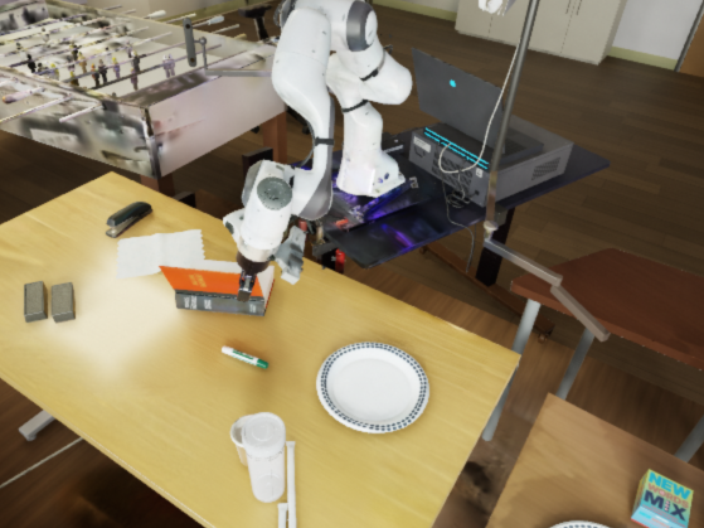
Q1. Tell me the distance from the viewpoint to the surface at 649,435.
A. 19.3 ft B. 7.0 ft C. 11.6 ft
A1. B

Q2. How far into the scene is the white tissue @ 130,261, counting from the camera?
A. 5.3 ft B. 2.9 ft C. 1.5 ft D. 0.8 ft
A2. A

Q3. distance from camera to the white plate @ 372,384?
A. 4.3 ft B. 2.0 ft
A3. A

Q4. Quick one: depth of the clear container @ 270,479?
A. 7.4 ft B. 11.0 ft C. 3.3 ft D. 5.0 ft
A4. C

Q5. What's the depth to the wrapped straw @ 290,464?
A. 3.7 ft B. 2.4 ft
A5. A

Q6. Let me know the depth of the surface at 432,290.
A. 9.0 ft B. 5.1 ft
A6. A

